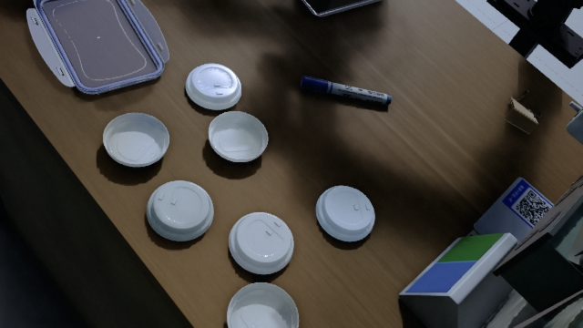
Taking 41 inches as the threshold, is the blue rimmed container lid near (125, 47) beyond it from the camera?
No.

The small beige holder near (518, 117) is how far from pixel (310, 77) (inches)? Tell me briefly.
roughly 14.1 inches

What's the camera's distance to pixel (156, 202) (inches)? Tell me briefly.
Approximately 25.6 inches.

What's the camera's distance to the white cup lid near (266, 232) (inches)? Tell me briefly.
Somewhere near 26.2 inches.

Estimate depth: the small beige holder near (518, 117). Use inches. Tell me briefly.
35.4 inches from the camera.

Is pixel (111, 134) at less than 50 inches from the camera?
Yes.

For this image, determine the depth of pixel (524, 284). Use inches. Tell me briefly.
20.1 inches or so.

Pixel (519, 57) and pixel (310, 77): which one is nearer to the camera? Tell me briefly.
Pixel (310, 77) is in front.

